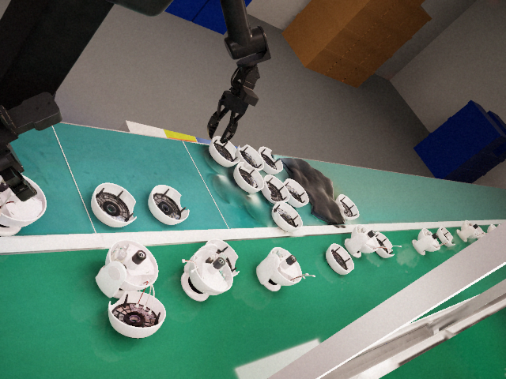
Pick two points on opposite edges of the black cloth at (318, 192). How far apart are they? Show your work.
Real span ≈ 32.6 cm
Opposite edges: (298, 158), (338, 224)
Apparent span = √((338 - 298)² + (224 - 158)²) = 77 px
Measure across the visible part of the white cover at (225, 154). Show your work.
Real span ≈ 11.2 cm
Opposite edges: (211, 140), (235, 164)
Apparent span = √((235 - 211)² + (164 - 140)²) = 34 px
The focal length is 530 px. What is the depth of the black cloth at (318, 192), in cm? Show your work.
Depth = focal length · real span / apparent span = 530 · 32.6 / 77 = 224.4 cm
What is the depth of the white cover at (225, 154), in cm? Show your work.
Depth = focal length · real span / apparent span = 530 · 11.2 / 34 = 174.6 cm
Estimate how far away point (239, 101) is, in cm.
171.9
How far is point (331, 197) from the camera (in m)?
2.200
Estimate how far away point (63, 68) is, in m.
1.386
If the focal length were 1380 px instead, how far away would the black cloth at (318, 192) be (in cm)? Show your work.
Depth = focal length · real span / apparent span = 1380 · 32.6 / 77 = 584.3 cm
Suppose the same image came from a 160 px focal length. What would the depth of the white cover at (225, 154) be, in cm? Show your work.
Depth = focal length · real span / apparent span = 160 · 11.2 / 34 = 52.7 cm
